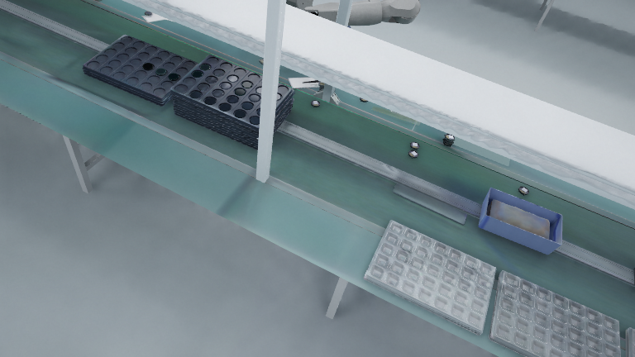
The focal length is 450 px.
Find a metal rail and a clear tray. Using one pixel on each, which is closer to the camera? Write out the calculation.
Metal rail: at (398, 176), depth ≈ 181.3 cm
Clear tray: at (416, 263), depth ≈ 153.0 cm
Depths: 153.0 < 181.3
Answer: clear tray
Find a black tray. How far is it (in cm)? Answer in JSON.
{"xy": [184, 93], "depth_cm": 176.3}
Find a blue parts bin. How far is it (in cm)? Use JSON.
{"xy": [527, 216], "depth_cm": 167.1}
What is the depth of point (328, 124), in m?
1.985
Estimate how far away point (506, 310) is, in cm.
144.9
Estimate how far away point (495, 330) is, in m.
1.395
